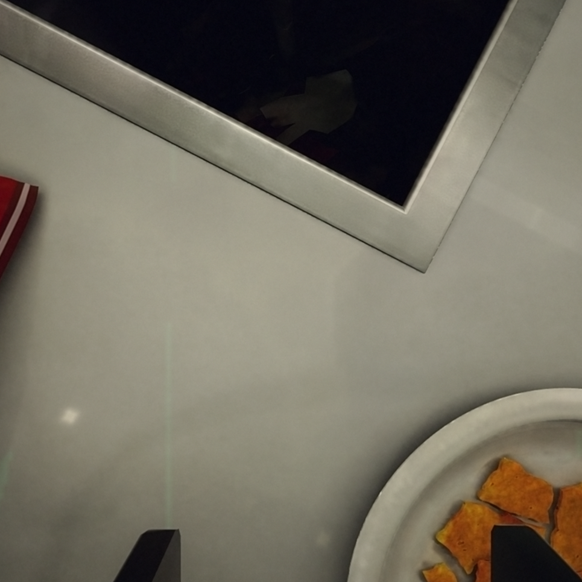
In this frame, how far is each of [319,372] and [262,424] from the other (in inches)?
1.13

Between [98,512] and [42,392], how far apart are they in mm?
49

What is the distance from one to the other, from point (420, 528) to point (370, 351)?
0.065m

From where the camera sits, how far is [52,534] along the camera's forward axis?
14.7cm

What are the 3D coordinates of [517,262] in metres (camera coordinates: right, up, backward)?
(0.085, 0.011, -0.148)

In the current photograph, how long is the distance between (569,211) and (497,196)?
2.8cm

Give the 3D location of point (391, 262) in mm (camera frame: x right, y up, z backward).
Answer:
(37, 11, -147)

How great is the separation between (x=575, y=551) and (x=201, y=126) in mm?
206

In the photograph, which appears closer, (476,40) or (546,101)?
(546,101)

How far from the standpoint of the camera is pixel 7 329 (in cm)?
14.5

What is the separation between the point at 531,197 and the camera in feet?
0.485

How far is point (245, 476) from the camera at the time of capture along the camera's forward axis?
5.82 inches

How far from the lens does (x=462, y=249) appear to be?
0.148 m

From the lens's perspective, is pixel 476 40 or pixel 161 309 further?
pixel 476 40

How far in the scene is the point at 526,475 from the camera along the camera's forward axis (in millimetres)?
143

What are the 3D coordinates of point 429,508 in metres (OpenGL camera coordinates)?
(0.049, -0.078, -0.142)

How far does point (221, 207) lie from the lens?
14.5 cm

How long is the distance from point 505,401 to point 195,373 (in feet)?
0.355

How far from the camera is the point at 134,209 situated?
0.145 m

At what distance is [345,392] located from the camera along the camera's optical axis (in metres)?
0.148

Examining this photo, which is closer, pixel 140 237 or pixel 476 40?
pixel 140 237
